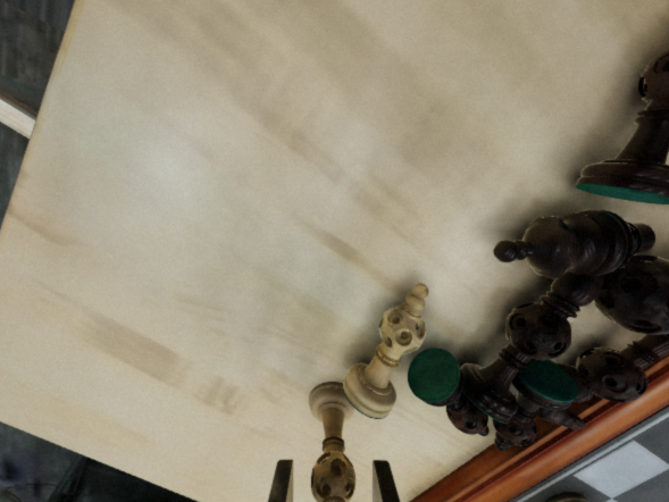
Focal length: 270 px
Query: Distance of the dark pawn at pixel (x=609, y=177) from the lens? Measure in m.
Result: approximately 0.099m
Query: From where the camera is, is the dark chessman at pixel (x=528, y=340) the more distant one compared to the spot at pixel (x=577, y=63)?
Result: yes
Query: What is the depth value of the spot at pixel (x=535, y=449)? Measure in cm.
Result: approximately 16.6cm
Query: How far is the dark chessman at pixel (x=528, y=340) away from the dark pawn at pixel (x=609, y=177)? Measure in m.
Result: approximately 0.074m
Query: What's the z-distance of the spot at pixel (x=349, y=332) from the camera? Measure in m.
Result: approximately 0.148m
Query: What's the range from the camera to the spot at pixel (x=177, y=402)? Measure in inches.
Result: approximately 6.6in
